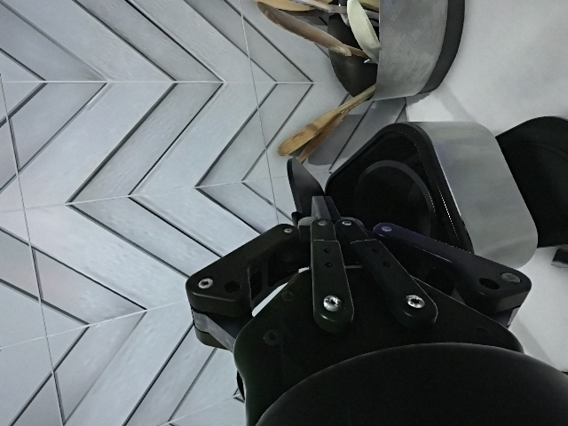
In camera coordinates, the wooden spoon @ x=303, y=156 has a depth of 0.363 m.
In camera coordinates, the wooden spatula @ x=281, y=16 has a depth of 0.266 m.
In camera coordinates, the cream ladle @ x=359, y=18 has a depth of 0.308 m.
